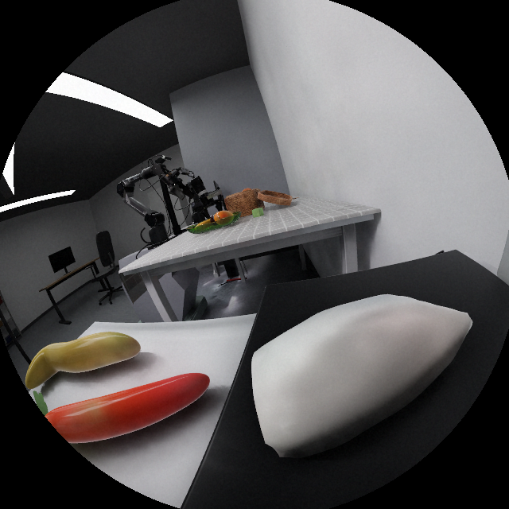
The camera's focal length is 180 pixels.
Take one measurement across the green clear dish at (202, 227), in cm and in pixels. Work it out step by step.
True size ~ 21.9 cm
Edge pixels: (187, 231), (240, 216)
Size in the image = sqrt((240 - 187)**2 + (231 - 216)**2) = 55 px
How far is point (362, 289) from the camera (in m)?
0.129
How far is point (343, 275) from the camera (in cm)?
15.8
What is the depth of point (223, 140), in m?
2.100
